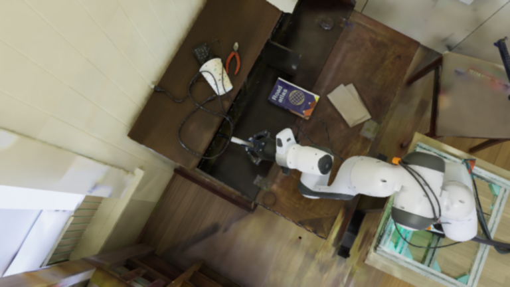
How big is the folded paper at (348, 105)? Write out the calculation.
True size: about 18.1 cm
Opposite edges: (338, 87), (358, 123)
Size in the image = sqrt((358 - 338)^2 + (123 - 87)^2) = 41 px
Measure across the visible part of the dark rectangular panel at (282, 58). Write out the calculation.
True size: about 14.7 cm
Opposite edges: (264, 50), (297, 65)
Size in the image = sqrt((297 - 264)^2 + (65 - 50)^2) = 36 px
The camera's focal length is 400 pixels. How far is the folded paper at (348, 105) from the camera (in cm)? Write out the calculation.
Distance from the camera = focal length * true size / size in the image = 400 * 18.1 / 41 = 176.6 cm
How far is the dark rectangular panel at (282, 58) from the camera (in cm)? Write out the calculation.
Distance from the camera = focal length * true size / size in the image = 400 * 14.7 / 36 = 163.3 cm
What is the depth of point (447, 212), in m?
1.082
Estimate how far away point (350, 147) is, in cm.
170.0
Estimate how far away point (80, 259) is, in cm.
149.6
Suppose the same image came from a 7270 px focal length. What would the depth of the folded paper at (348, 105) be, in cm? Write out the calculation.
Distance from the camera = focal length * true size / size in the image = 7270 * 18.1 / 41 = 3209.4 cm
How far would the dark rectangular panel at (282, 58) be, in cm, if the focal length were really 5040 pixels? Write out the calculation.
Distance from the camera = focal length * true size / size in the image = 5040 * 14.7 / 36 = 2058.0 cm
